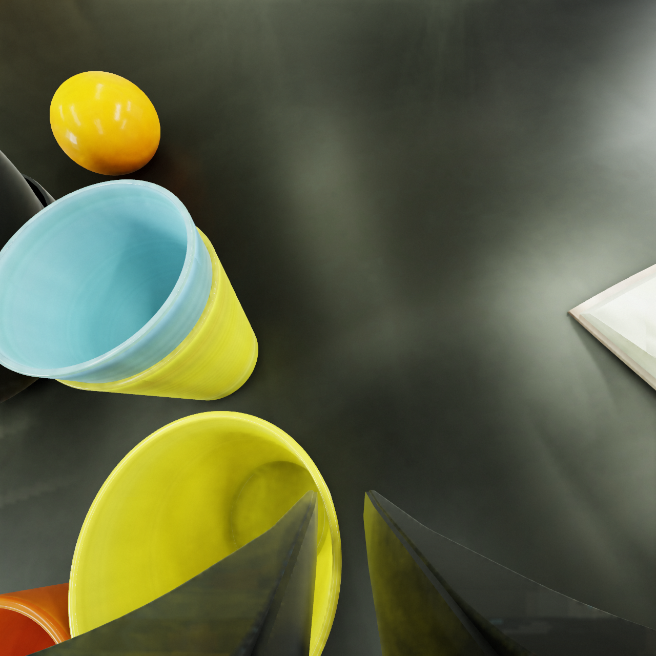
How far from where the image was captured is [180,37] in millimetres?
364

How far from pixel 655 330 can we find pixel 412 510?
0.485 feet

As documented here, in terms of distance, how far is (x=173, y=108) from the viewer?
0.314 meters

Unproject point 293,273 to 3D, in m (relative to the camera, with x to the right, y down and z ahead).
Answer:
(-0.023, -0.037, 0.223)

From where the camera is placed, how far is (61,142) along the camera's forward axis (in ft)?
0.806

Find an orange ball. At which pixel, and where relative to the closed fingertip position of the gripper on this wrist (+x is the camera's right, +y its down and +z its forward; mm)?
(97, 104), offset (-169, -211, 140)

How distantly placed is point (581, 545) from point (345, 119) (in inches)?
12.46

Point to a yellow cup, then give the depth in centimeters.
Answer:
[192,365], 13.0 centimeters

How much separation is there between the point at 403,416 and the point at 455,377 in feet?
0.120

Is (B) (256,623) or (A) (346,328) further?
(A) (346,328)

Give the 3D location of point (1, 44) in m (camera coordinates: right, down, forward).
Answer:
(-0.413, -0.359, 0.417)

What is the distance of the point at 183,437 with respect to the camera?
0.114 m

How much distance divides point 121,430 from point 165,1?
20.04 inches

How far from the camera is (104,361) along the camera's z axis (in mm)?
98

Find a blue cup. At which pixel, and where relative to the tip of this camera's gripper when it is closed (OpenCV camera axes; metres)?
(128,310), offset (-0.106, -0.060, 0.073)

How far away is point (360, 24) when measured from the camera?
1.072 feet

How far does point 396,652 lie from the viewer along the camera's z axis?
57 mm

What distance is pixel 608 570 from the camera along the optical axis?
0.142m

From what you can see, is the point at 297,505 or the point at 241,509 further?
the point at 241,509

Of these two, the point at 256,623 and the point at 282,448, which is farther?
the point at 282,448
